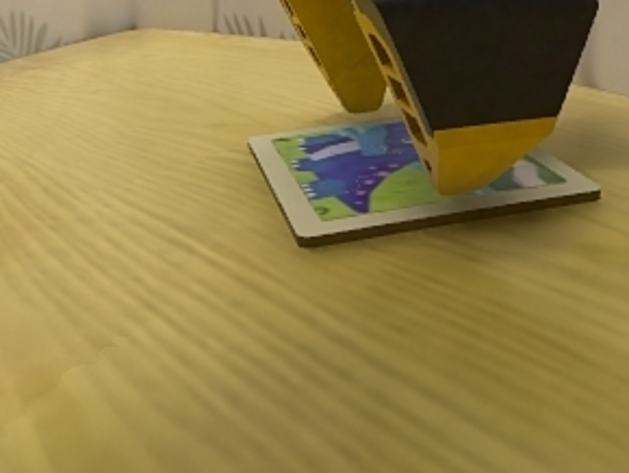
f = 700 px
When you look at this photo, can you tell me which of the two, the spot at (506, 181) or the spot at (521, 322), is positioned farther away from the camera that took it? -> The spot at (506, 181)
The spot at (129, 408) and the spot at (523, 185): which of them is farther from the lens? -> The spot at (523, 185)
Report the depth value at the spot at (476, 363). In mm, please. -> About 143 mm
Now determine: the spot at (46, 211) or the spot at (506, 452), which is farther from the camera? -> The spot at (46, 211)
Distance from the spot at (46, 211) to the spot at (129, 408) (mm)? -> About 135 mm
